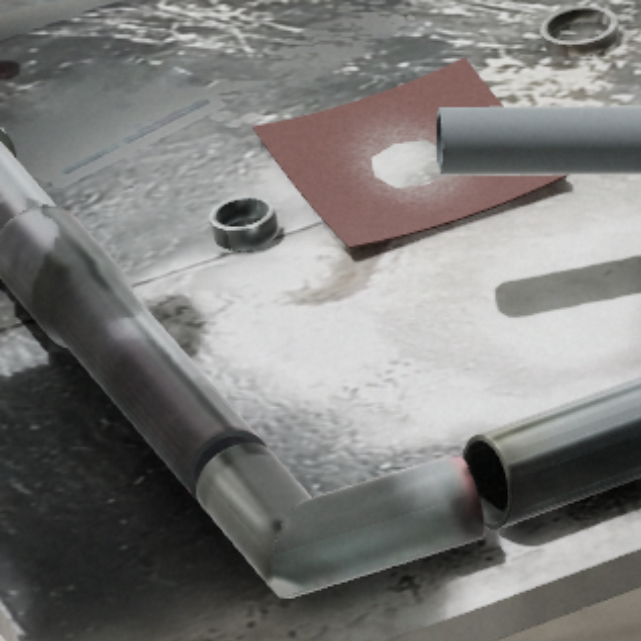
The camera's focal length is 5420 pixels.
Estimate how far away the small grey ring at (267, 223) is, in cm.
175.4
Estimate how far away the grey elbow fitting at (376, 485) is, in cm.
162.6
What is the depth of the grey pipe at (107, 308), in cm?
176.7
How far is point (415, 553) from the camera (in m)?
1.597
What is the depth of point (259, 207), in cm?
177.8
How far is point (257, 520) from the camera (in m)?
1.592
